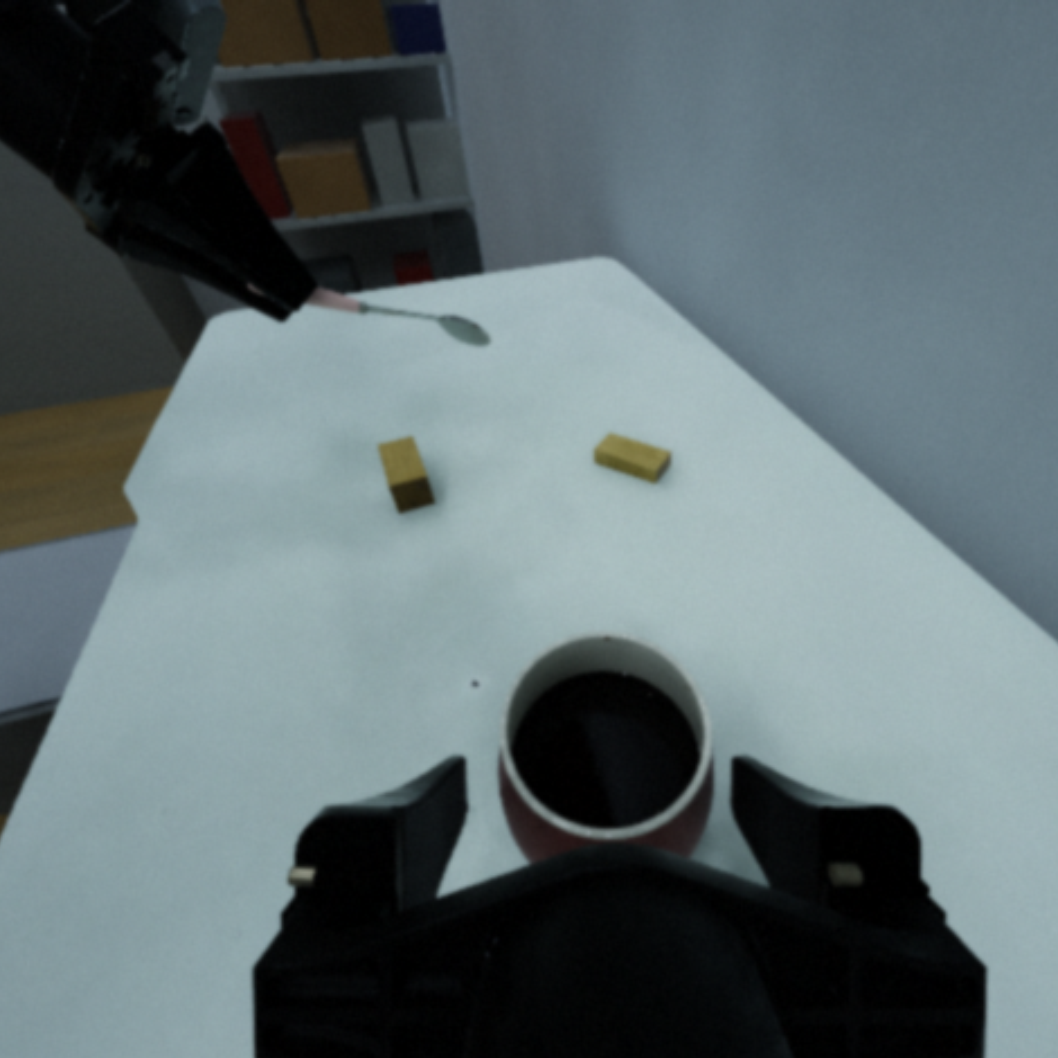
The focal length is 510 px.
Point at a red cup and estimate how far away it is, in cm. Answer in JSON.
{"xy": [584, 766], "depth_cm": 20.6}
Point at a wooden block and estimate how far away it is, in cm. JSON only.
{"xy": [608, 451], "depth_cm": 41.5}
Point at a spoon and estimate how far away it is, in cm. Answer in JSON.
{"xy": [453, 327], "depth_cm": 34.9}
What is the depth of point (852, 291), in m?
0.39
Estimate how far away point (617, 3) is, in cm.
60.7
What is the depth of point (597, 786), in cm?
20.1
